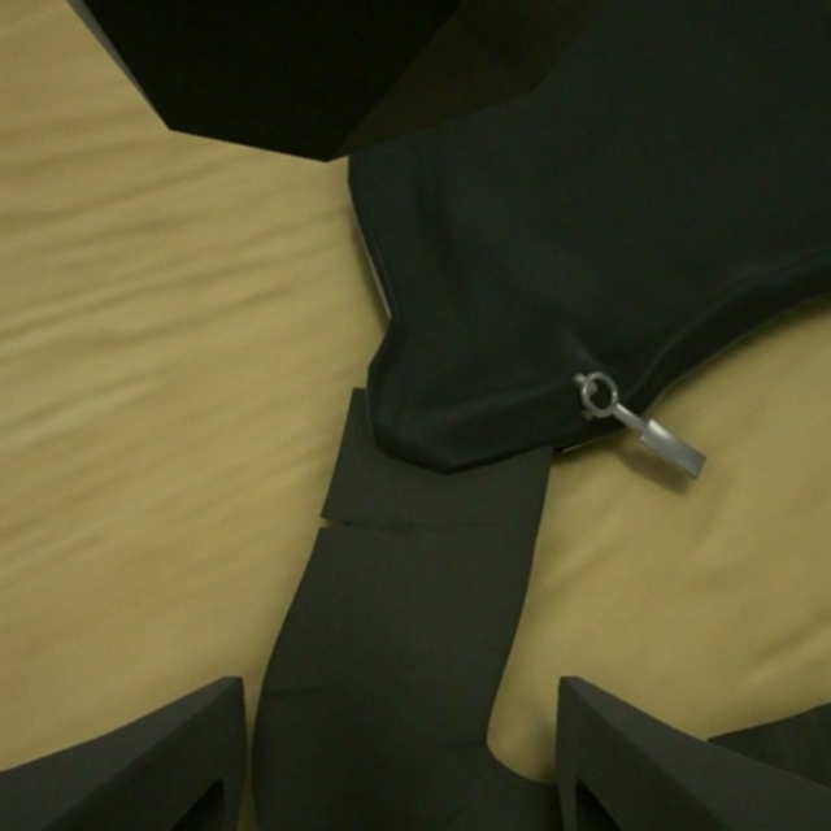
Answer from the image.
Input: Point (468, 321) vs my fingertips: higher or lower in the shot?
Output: Higher
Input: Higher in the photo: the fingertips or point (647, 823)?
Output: The fingertips
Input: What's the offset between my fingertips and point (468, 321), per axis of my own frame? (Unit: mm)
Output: Right 12 mm; up 47 mm; forward 58 mm
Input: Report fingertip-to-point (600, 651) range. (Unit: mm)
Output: About 43 mm
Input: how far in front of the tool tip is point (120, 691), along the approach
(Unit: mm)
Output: About 21 mm
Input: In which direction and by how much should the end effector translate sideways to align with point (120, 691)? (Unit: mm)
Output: Left 47 mm
